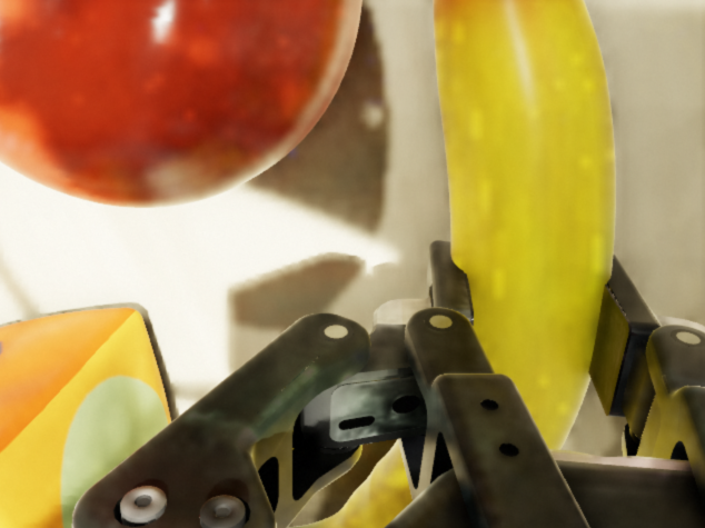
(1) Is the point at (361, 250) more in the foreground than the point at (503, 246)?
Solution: No
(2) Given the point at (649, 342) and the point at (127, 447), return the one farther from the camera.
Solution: The point at (127, 447)
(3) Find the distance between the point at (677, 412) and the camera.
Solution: Roughly 104 millimeters
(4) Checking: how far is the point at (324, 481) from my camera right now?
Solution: Roughly 122 millimeters
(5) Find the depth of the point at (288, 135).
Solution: Roughly 114 millimeters
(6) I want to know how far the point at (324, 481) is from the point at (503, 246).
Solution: Roughly 57 millimeters
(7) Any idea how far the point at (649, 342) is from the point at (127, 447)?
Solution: Roughly 114 millimeters
